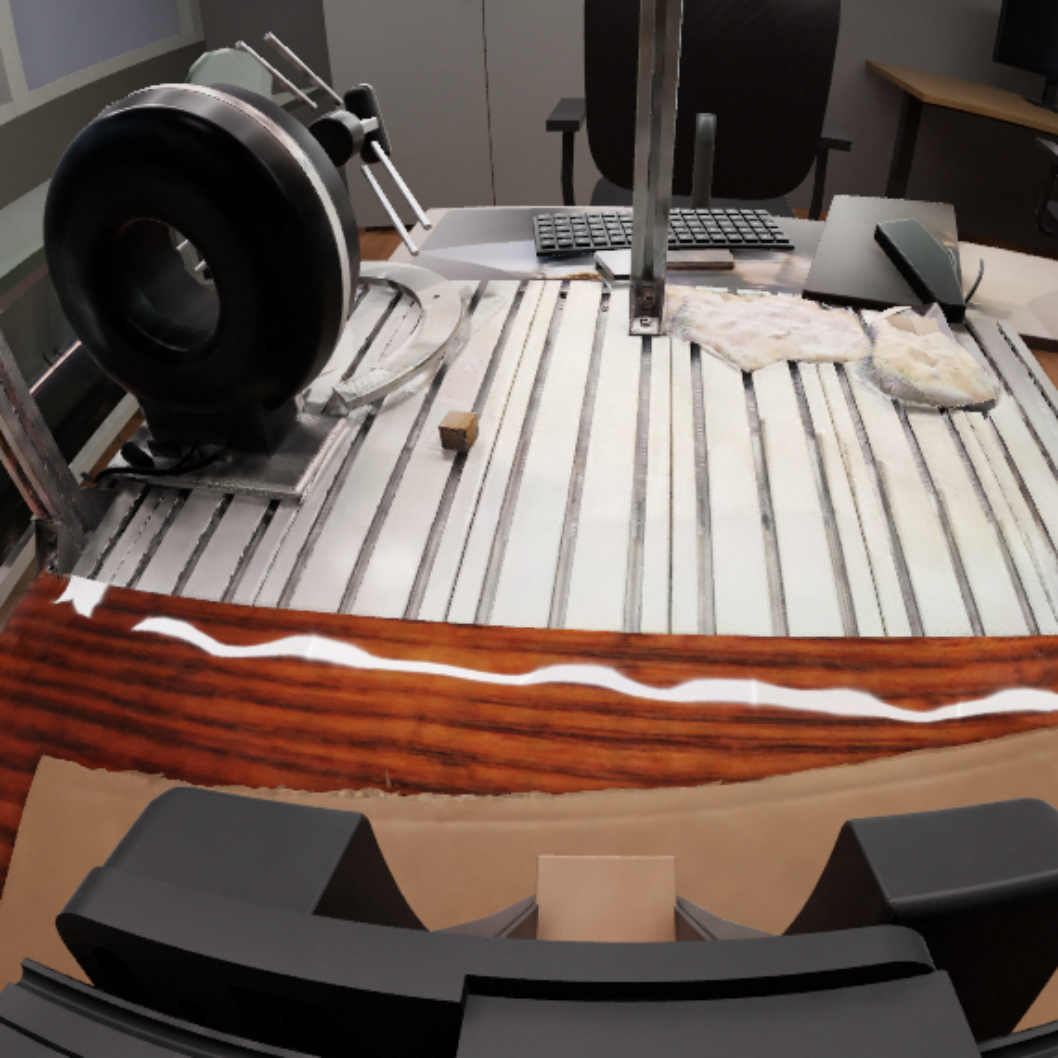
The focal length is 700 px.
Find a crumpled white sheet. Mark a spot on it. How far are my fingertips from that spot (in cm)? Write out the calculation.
Where the fingertips would meet: pixel (602, 910), depth ≈ 14.2 cm
Crumpled white sheet: pixel (830, 331), depth ≈ 58.2 cm
Forward = object depth - fingertip depth = 58.2 - 14.2 = 44.0 cm
Right of the fingertips ≈ 19.2 cm
Down from the fingertips ≈ -25.8 cm
Distance = sqrt(forward^2 + right^2 + down^2) = sqrt(44.0^2 + 19.2^2 + (-25.8)^2) = 54.5 cm
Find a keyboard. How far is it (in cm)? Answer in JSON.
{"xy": [689, 234], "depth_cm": 71.0}
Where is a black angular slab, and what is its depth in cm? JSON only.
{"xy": [912, 244], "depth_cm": 67.0}
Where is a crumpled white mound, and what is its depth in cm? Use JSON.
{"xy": [910, 372], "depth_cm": 51.8}
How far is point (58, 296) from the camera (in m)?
0.364
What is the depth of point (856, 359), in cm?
55.2
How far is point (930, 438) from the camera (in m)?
0.483
